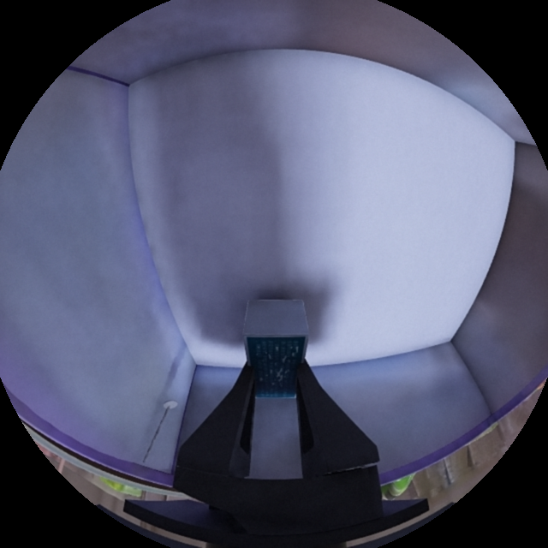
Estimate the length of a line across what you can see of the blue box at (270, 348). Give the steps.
Physical size ≈ 3.1 cm
Endpoints: (244, 348), (306, 348)
Size in the image = 306 - 244 = 62 px
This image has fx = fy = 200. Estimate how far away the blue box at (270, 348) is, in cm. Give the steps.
Depth = focal length * physical size / size in the image = 200 * 3.1 / 62 = 10.0 cm
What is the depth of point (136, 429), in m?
0.079
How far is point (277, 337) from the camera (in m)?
0.091
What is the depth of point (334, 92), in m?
0.067
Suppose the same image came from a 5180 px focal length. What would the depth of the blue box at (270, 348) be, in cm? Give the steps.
Depth = focal length * physical size / size in the image = 5180 * 3.1 / 62 = 259.0 cm
